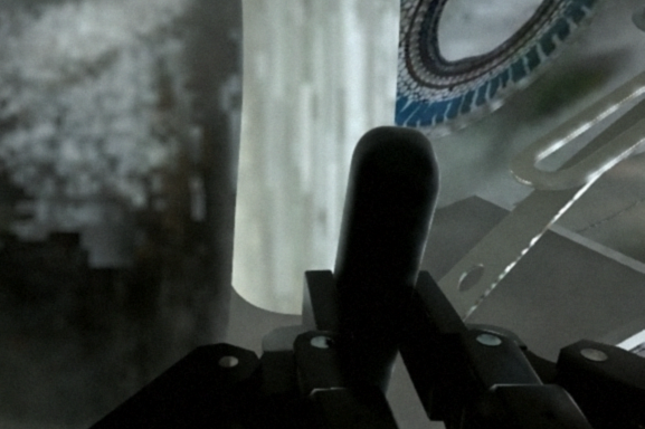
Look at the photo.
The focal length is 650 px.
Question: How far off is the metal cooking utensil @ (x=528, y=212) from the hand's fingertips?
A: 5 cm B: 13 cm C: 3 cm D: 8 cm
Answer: B

